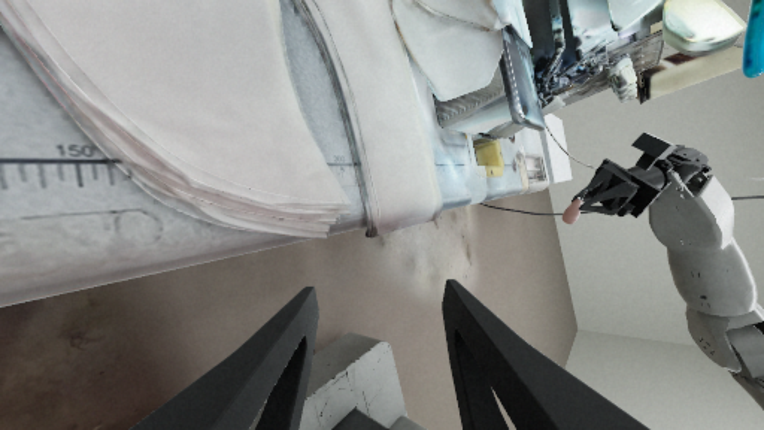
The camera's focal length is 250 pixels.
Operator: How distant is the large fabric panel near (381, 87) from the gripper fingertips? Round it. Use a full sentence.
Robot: The large fabric panel near (381, 87) is located 24 centimetres from the end effector's fingertips.
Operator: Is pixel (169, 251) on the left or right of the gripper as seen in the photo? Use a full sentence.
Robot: To bring the tool in line with pixel (169, 251), nudge it left.
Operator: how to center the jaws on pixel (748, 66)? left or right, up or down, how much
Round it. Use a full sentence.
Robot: You point straight at pixel (748, 66) after moving 28 centimetres to the right and 7 centimetres up.
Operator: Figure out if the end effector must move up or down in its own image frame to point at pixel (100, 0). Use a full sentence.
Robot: For the jaws to point directly at pixel (100, 0), the camera frame direction is up.
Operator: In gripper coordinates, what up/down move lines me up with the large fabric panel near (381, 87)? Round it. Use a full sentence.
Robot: The TCP, moving up or down in gripper coordinates to center on the large fabric panel near (381, 87), needs to go 5 centimetres up.
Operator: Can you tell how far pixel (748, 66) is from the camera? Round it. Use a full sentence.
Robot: Measured from the camera, pixel (748, 66) is 20 centimetres away.
